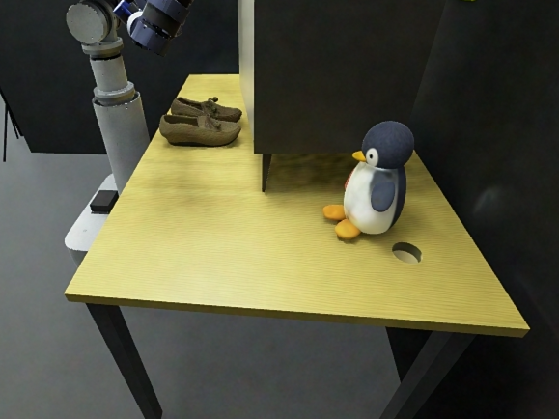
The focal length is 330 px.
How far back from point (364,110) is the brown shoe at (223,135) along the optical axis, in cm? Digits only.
26
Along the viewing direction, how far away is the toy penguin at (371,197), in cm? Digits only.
65
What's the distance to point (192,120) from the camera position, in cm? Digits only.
99
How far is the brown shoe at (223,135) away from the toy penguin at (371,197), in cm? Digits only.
50
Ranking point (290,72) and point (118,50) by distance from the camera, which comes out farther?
point (118,50)
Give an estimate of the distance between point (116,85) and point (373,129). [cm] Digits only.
82
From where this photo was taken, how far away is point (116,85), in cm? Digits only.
100
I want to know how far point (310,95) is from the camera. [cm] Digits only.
67
